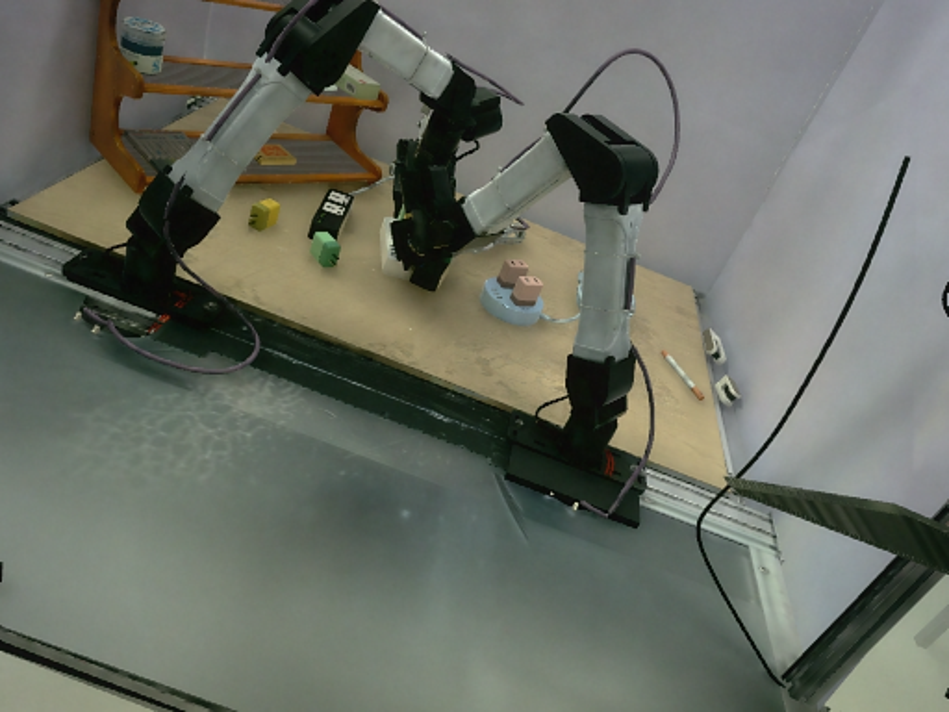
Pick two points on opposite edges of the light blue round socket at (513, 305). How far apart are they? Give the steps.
Physical size ≈ 12.3 cm
Endpoints: (482, 291), (546, 320)
Size in pixels = √((546 - 482)² + (320 - 291)²) = 70 px
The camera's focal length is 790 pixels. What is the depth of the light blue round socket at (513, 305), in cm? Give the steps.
Distance from the camera = focal length · physical size / size in pixels = 790 · 12.3 / 70 = 138.8 cm
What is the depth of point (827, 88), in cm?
151.8
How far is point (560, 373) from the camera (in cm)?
125.3
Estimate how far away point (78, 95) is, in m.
1.257
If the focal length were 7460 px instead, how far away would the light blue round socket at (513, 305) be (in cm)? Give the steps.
Distance from the camera = focal length · physical size / size in pixels = 7460 · 12.3 / 70 = 1310.8 cm
